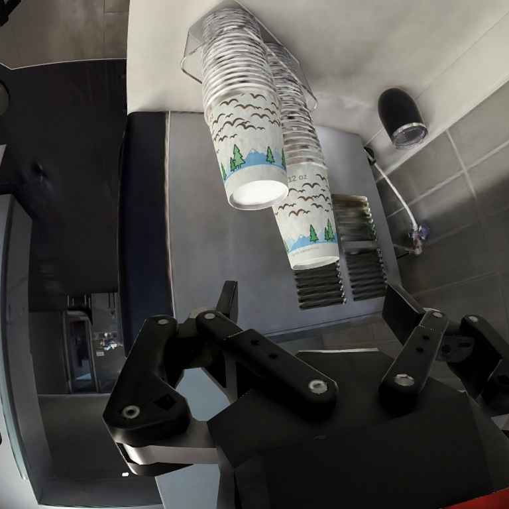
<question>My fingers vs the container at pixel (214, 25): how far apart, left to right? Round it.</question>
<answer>left: 9 cm</answer>
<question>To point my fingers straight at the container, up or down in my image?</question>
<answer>up</answer>
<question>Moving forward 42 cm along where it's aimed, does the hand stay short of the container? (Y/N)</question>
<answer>N</answer>
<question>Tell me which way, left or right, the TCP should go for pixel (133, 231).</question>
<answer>left</answer>
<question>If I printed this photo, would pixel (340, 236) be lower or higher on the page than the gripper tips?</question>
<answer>higher</answer>
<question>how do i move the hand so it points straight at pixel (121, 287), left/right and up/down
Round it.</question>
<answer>left: 24 cm, down: 10 cm</answer>
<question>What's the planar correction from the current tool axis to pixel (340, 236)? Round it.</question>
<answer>right: 11 cm, down: 7 cm</answer>
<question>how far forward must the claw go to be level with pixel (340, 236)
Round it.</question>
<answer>38 cm</answer>
